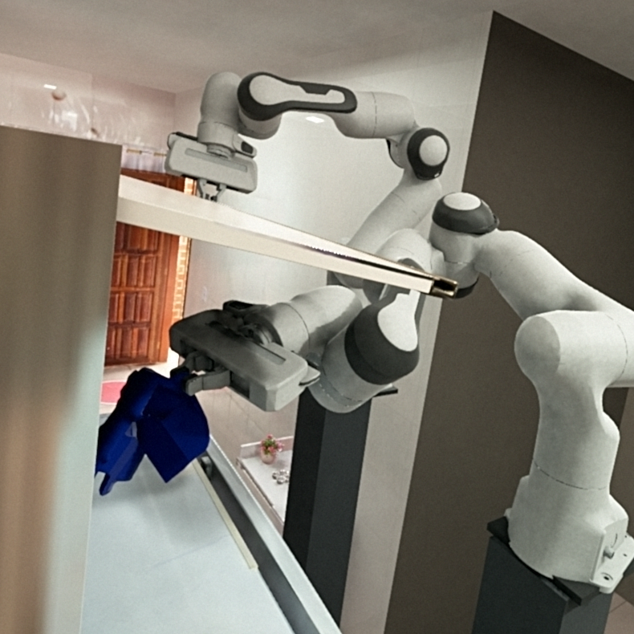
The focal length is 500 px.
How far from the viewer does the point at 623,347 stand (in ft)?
2.215

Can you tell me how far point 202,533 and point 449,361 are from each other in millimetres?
1525

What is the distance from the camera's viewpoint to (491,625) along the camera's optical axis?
0.855 m

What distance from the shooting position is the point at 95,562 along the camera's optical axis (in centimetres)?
72.8

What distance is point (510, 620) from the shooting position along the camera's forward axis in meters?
0.821

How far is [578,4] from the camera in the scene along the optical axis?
154.6cm

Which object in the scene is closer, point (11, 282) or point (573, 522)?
point (11, 282)

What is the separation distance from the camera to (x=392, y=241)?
2.908ft

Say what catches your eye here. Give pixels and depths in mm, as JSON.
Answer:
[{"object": "blue cloth", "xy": [162, 424], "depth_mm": 613}]

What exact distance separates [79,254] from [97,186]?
4.0cm

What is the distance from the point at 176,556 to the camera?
2.459 ft

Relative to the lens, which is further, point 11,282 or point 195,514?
point 195,514

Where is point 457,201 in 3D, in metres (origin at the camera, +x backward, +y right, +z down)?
(-0.877, 0.257, -0.215)

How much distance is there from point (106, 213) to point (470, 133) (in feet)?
5.967

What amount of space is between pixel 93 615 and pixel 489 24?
2016mm

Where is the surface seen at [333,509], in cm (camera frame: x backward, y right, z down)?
(-138.9, 5.1, 49.2)

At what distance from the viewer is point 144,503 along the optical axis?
0.849m

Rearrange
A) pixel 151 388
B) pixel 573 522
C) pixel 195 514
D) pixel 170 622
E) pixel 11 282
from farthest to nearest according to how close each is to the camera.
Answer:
pixel 195 514
pixel 573 522
pixel 170 622
pixel 151 388
pixel 11 282
